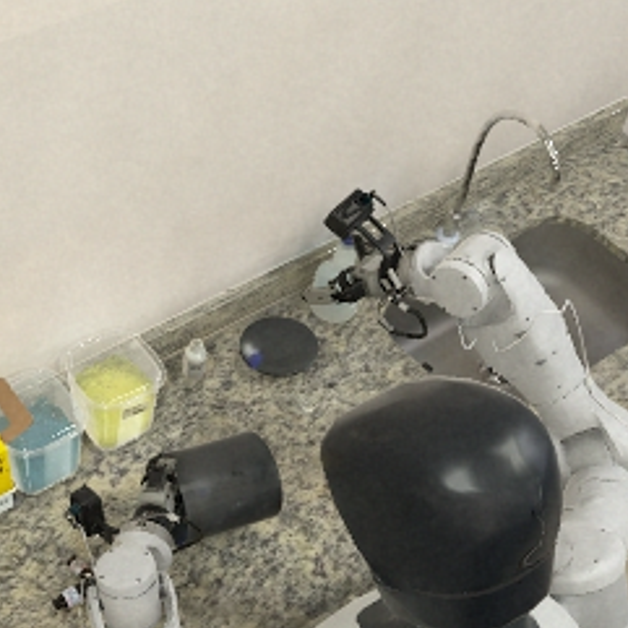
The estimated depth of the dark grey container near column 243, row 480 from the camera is 1.57 metres.
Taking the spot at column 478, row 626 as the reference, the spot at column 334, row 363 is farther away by 1.01 metres.
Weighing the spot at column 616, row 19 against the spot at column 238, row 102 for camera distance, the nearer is the spot at column 238, row 102.
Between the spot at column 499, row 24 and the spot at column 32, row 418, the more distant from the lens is the spot at column 499, row 24.
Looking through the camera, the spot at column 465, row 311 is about 1.41 metres away.
